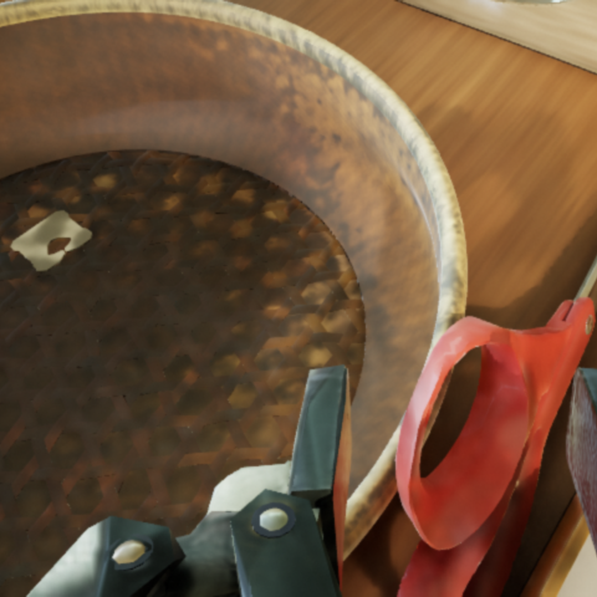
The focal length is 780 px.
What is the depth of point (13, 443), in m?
0.240
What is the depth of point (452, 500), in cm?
18.0
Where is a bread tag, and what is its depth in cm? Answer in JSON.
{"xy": [47, 228], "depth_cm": 29.0}
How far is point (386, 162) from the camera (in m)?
0.277
